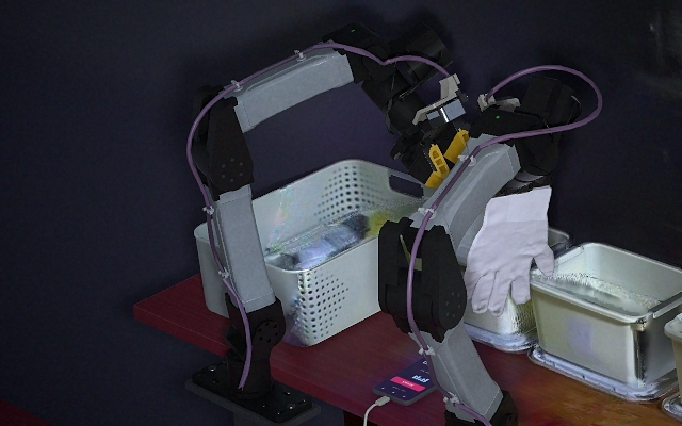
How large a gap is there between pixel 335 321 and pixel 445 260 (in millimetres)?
782

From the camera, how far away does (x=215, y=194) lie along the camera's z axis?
10.782 ft

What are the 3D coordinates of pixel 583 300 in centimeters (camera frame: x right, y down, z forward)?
(34.7, 12.6, 340.6)

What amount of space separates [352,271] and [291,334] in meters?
0.135

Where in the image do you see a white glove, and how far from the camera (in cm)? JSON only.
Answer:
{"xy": [512, 228], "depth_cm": 331.2}

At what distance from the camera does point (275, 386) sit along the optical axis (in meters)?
3.462

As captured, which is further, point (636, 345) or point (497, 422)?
point (636, 345)

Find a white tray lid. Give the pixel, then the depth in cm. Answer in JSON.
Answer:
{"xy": [655, 391], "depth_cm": 340.5}

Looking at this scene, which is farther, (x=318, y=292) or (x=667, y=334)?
(x=318, y=292)

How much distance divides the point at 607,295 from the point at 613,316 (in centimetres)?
22.2

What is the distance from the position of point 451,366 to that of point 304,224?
94.5 cm

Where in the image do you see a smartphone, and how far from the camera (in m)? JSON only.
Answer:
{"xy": [418, 381], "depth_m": 3.483}

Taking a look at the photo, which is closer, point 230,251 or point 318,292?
point 230,251

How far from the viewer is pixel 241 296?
11.064ft

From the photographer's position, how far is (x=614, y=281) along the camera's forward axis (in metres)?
3.569

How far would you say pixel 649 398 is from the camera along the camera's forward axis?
3.392 meters

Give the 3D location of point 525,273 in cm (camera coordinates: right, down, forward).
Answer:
(26.2, 8.5, 338.2)

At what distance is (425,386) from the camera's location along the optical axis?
11.383ft

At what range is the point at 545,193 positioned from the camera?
10.813ft

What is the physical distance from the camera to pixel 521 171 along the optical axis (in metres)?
3.010
